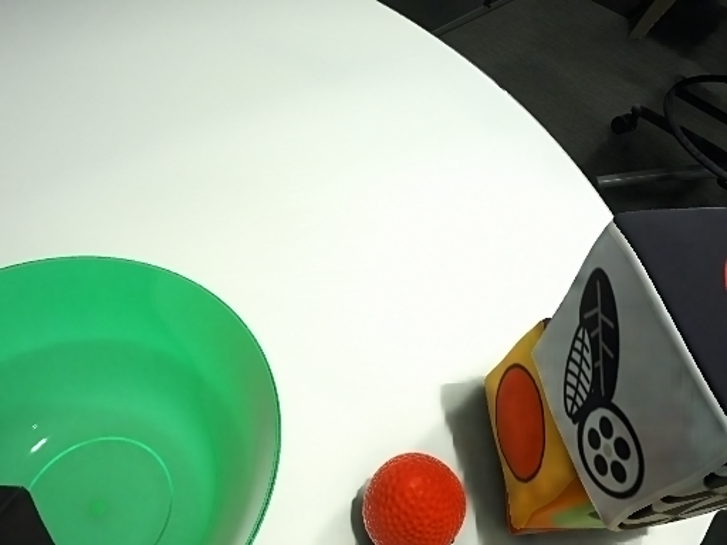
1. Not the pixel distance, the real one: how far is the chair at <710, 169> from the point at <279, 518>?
1.348 m
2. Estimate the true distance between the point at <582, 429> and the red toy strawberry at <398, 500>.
0.077 m
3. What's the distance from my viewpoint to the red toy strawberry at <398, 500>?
0.233 m
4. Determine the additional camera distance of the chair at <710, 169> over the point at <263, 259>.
0.937 m
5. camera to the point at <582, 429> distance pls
0.207 m
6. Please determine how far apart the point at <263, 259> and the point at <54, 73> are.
0.232 m
